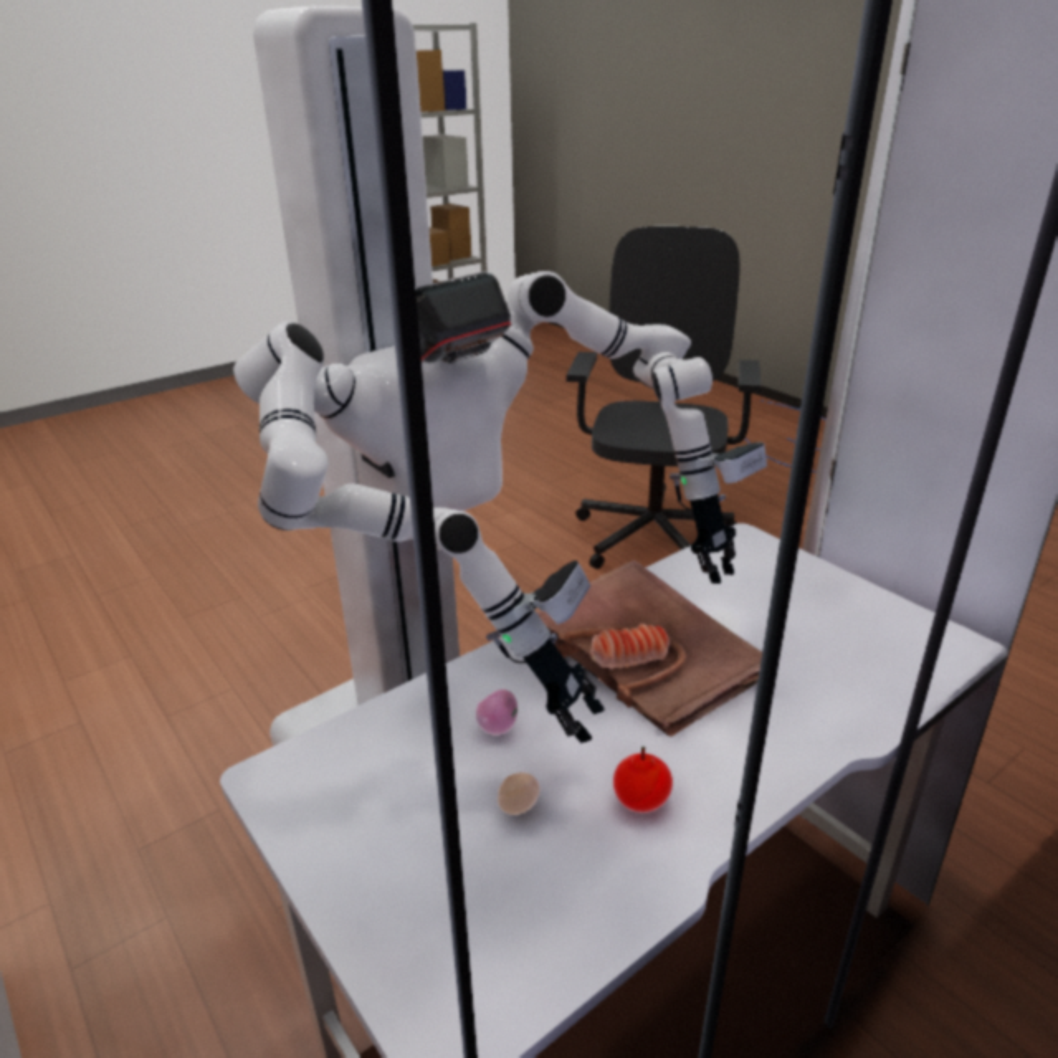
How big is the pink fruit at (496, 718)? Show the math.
True span ≈ 6.7 cm
Edge pixels: (496, 691), (496, 735)
Span in pixels = 735 − 691 = 44 px
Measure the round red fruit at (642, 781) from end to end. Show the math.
True span ≈ 8.0 cm
Edge pixels: (621, 803), (662, 762)
Span in pixels = √((662 − 621)² + (803 − 762)²) = 58 px
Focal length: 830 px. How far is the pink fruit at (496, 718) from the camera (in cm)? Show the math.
Distance = focal length × true span / span in pixels = 830 × 6.7 / 44 = 126.4 cm
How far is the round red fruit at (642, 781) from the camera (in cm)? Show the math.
Distance = focal length × true span / span in pixels = 830 × 8.0 / 58 = 114.5 cm
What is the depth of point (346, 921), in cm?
103.0
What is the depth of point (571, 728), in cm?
110.9
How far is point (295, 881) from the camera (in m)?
1.080
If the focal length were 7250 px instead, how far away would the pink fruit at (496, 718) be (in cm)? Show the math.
Distance = focal length × true span / span in pixels = 7250 × 6.7 / 44 = 1104.0 cm
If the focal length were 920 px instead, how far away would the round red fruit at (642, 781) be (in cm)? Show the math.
Distance = focal length × true span / span in pixels = 920 × 8.0 / 58 = 126.9 cm
